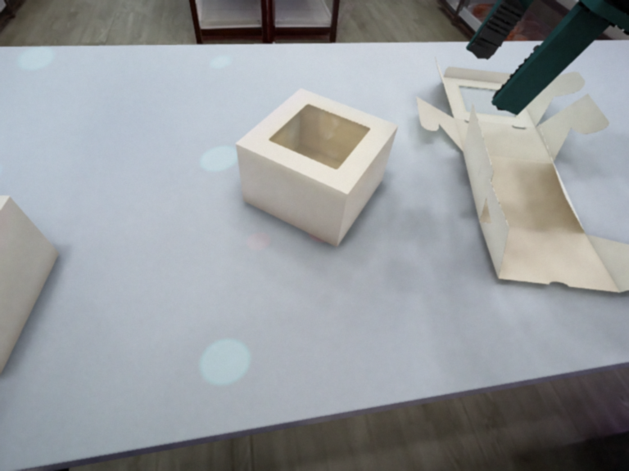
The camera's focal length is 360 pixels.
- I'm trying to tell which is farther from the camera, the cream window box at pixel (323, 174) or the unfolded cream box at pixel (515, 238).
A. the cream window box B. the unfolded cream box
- B.
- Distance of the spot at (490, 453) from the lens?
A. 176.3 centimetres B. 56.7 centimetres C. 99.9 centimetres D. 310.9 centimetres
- C.
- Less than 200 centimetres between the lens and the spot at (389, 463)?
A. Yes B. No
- A.
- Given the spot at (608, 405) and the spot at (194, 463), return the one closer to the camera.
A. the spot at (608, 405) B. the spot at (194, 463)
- B.
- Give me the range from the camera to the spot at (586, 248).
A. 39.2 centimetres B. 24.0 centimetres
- A.
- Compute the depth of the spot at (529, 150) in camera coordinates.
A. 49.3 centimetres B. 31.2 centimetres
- A.
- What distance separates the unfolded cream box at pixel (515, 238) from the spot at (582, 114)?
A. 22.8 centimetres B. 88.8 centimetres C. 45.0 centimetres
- A.
